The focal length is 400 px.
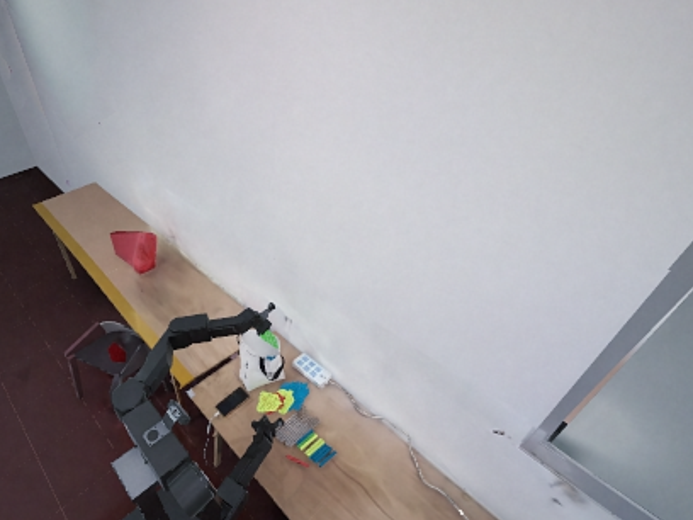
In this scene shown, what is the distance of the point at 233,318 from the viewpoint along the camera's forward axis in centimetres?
163.0

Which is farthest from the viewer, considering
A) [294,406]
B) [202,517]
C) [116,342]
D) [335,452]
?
[116,342]

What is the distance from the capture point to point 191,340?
5.293ft

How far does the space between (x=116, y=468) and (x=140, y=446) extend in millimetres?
157

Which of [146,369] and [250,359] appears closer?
[146,369]

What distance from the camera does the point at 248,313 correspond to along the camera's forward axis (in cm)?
166.4

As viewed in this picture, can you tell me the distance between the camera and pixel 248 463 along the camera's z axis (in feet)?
5.081

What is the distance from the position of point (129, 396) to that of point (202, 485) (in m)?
0.418

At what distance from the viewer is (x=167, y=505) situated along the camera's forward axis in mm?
1933

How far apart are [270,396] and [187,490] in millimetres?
858

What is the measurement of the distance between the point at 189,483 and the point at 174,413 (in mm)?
221

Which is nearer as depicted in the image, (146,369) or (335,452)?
(146,369)

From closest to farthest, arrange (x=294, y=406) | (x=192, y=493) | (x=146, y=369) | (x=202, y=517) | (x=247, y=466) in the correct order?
1. (x=192, y=493)
2. (x=202, y=517)
3. (x=146, y=369)
4. (x=247, y=466)
5. (x=294, y=406)

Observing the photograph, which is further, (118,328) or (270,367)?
(118,328)

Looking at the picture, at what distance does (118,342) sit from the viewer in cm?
244.0

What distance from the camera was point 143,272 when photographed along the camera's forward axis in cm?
249.8

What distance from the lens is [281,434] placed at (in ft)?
6.010

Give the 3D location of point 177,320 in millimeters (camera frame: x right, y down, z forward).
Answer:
(-694, 261, 1592)

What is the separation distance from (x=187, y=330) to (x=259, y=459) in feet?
1.934

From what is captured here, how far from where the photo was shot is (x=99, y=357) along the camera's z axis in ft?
7.631

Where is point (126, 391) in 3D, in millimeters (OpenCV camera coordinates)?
(-774, 484, 1309)

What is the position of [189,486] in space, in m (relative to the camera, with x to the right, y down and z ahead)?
(-0.452, 0.682, 1.119)

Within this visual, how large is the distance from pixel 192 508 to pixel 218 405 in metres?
0.788
